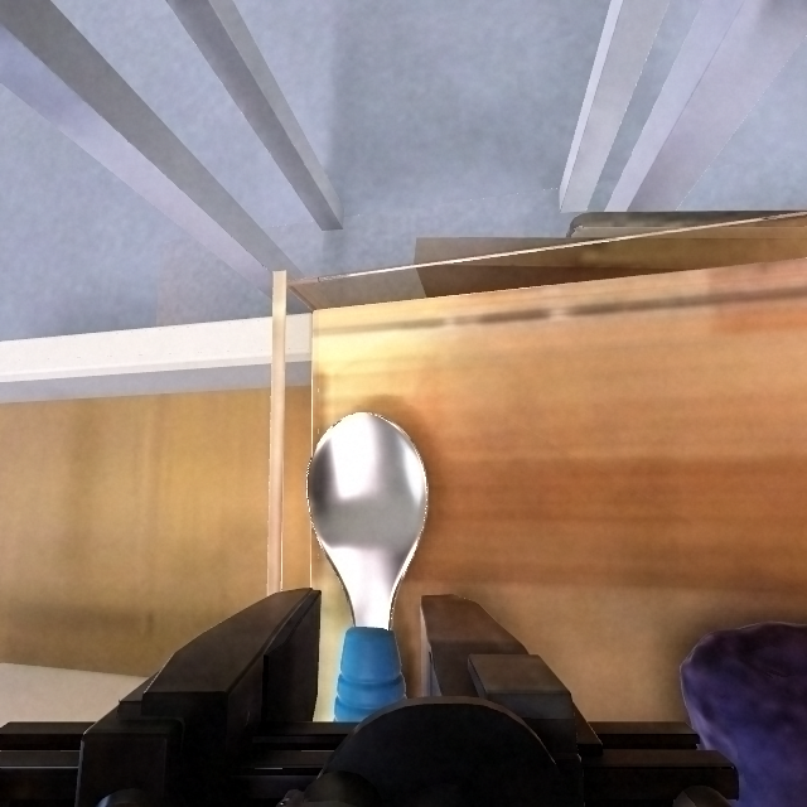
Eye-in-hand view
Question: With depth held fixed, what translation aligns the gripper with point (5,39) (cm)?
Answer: left by 20.5, then up by 26.7

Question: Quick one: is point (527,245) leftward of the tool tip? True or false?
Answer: false

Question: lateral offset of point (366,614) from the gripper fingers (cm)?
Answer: left by 0.2

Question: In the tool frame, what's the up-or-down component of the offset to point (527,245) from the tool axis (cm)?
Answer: up by 11.0

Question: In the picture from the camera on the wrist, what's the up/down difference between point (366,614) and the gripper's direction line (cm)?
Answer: up by 0.5

